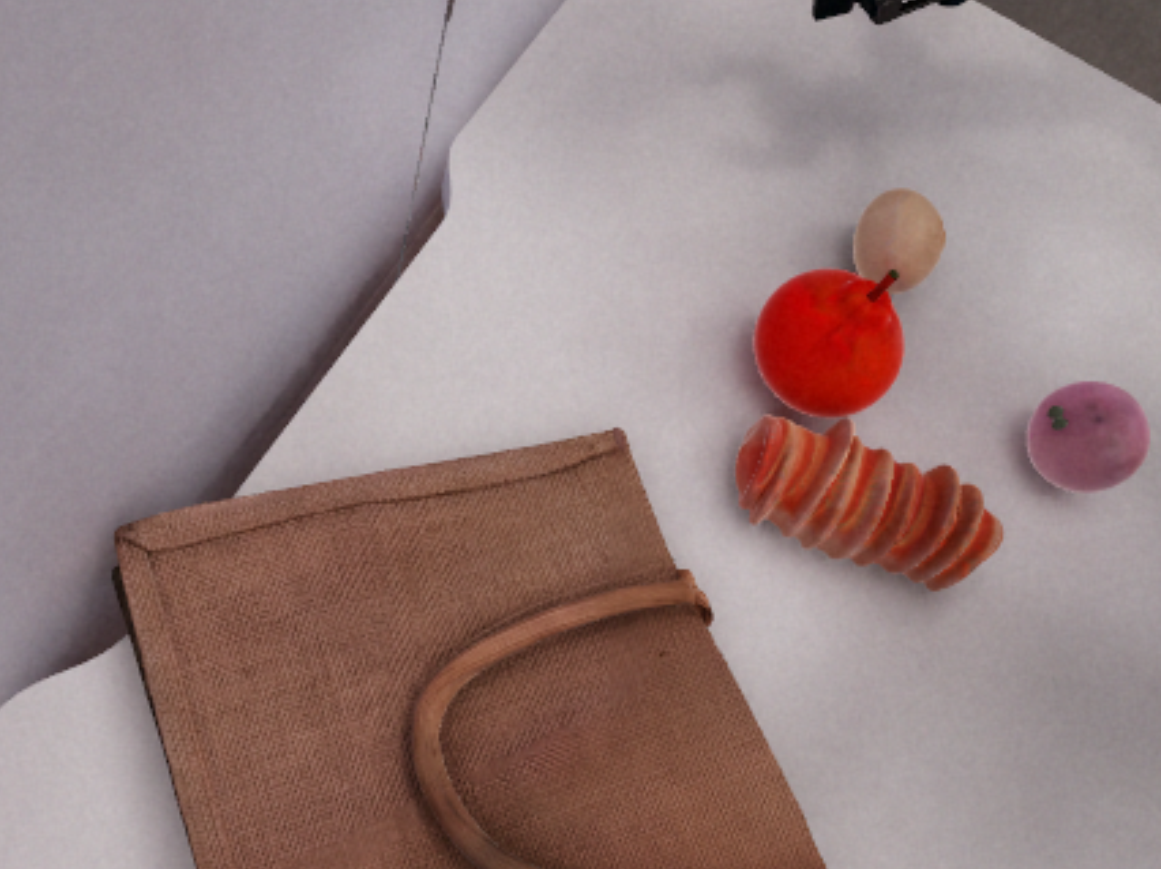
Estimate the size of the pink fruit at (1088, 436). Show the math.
True size ≈ 6.2 cm
Opposite edges: (1088, 382), (1088, 492)
Size in pixels = 492 − 382 = 110 px
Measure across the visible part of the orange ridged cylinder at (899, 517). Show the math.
True size ≈ 13.8 cm
Opposite edges: (741, 442), (986, 558)
Size in pixels = √((986 − 741)² + (558 − 442)²) = 271 px
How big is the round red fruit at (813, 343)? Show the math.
True size ≈ 7.9 cm
Opposite edges: (752, 343), (904, 343)
Size in pixels = 904 − 752 = 152 px
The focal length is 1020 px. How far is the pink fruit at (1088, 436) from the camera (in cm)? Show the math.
Depth = focal length × true size / size in pixels = 1020 × 6.2 / 110 = 57.5 cm
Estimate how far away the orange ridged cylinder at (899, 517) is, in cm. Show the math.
Depth = focal length × true size / size in pixels = 1020 × 13.8 / 271 = 51.9 cm
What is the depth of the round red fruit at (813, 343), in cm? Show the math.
Depth = focal length × true size / size in pixels = 1020 × 7.9 / 152 = 53.0 cm
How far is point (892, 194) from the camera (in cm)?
60.7
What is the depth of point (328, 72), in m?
0.401
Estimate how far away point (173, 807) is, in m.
0.435
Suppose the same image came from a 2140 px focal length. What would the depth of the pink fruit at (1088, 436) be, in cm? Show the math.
Depth = focal length × true size / size in pixels = 2140 × 6.2 / 110 = 120.6 cm
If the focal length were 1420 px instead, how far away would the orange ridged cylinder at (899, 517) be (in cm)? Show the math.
Depth = focal length × true size / size in pixels = 1420 × 13.8 / 271 = 72.3 cm
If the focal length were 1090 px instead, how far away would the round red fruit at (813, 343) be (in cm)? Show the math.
Depth = focal length × true size / size in pixels = 1090 × 7.9 / 152 = 56.7 cm
